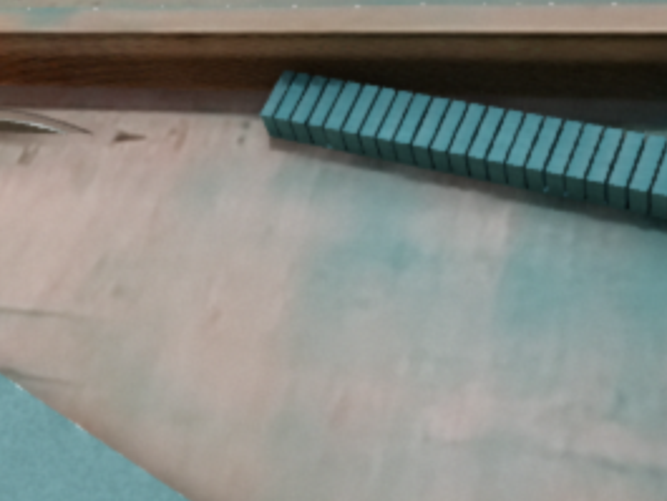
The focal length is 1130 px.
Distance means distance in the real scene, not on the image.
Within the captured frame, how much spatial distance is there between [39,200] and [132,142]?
53 millimetres

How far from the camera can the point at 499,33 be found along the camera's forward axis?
1.552 feet

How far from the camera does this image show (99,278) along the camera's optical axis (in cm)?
50.1

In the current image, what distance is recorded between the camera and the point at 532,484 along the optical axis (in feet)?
1.341

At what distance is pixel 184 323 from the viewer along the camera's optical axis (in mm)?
478

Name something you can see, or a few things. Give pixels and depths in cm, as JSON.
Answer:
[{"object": "narrow teal grooved strip", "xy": [527, 142], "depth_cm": 47.0}]

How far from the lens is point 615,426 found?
1.360ft

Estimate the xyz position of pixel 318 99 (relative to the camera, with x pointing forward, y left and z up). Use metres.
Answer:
(0.509, 0.007, 0.068)

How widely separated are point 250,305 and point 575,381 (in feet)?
0.445

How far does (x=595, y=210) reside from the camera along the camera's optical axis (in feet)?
1.527

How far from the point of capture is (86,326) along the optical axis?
488 mm

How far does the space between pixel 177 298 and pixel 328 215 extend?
0.075m

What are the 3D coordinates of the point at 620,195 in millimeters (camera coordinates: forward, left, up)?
(454, -111, 22)

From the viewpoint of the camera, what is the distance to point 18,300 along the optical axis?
1.652 feet
